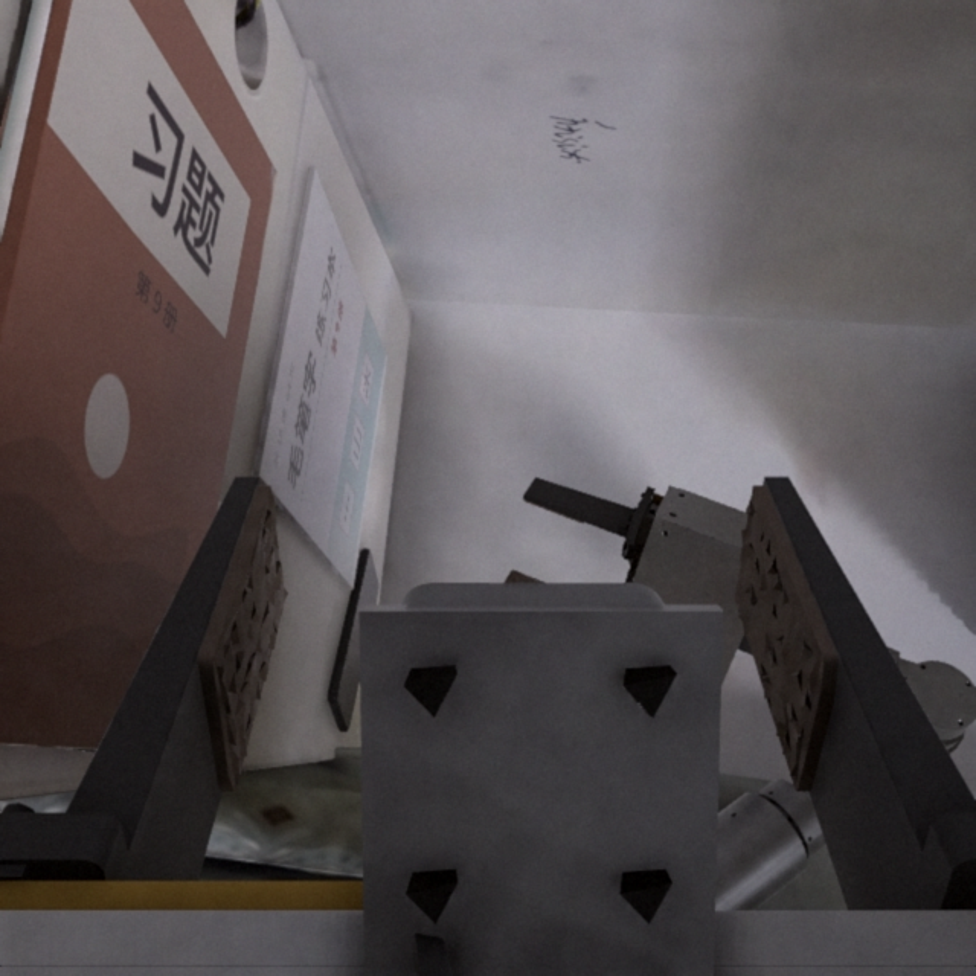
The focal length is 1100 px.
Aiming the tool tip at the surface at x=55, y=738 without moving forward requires 15.7 cm left and 17.1 cm down.
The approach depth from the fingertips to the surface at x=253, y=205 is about 38.9 cm.
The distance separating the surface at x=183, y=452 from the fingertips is 33.4 cm.
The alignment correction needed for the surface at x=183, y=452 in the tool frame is 14.0 cm left and 13.4 cm down.
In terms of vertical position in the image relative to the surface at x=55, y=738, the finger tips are further up.
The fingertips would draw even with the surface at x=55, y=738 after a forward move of 13.1 cm.
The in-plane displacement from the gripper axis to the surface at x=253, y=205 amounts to 12.1 cm left and 5.8 cm down.
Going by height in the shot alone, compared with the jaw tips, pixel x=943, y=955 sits lower.
